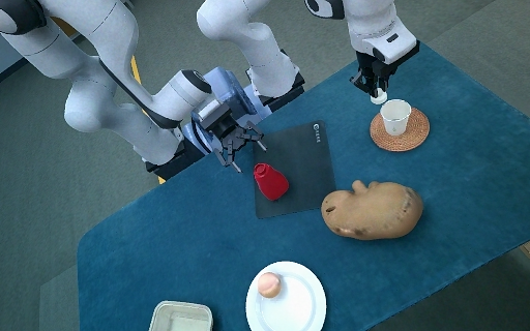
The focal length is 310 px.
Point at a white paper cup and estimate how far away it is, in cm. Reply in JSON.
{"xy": [393, 124], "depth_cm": 81.8}
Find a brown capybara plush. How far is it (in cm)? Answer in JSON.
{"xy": [377, 206], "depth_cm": 69.3}
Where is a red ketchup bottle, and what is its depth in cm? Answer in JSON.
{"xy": [269, 181], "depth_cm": 83.9}
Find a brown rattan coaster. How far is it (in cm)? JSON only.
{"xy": [419, 133], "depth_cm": 84.7}
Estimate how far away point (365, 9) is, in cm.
53.1
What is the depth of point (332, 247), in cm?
79.8
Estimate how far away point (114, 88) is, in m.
0.935
